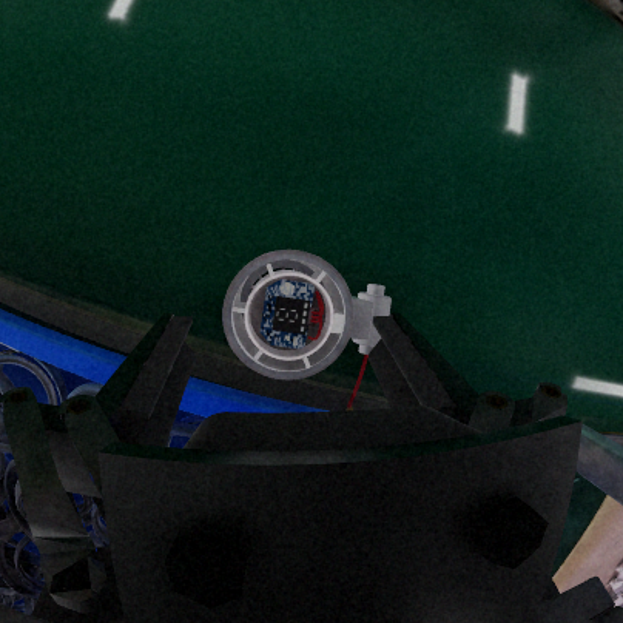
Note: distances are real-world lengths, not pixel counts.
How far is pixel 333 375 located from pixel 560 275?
0.590 ft

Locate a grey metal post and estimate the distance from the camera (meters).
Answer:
[612, 466], 0.193 meters

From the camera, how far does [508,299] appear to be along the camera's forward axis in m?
0.234

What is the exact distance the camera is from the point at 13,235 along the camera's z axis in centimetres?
19.3

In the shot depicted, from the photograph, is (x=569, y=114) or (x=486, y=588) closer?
(x=486, y=588)

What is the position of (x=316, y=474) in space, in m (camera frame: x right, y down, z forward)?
(0.000, 0.008, 0.017)

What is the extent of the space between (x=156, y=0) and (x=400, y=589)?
29.6cm

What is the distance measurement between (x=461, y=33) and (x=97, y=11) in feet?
0.860

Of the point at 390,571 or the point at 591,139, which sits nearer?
the point at 390,571

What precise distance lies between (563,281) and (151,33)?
335 millimetres

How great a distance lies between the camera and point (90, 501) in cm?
19.0

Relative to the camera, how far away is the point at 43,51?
0.174 meters

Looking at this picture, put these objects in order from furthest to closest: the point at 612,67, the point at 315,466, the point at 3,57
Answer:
1. the point at 612,67
2. the point at 3,57
3. the point at 315,466

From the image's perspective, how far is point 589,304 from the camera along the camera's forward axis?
24.4cm

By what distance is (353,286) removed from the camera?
22.1cm

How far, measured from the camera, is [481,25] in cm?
20.5

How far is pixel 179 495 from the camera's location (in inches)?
0.63

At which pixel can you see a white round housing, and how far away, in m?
(303,310), 0.171 m

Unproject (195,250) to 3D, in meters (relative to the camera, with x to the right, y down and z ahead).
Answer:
(-0.067, -0.035, 0.208)
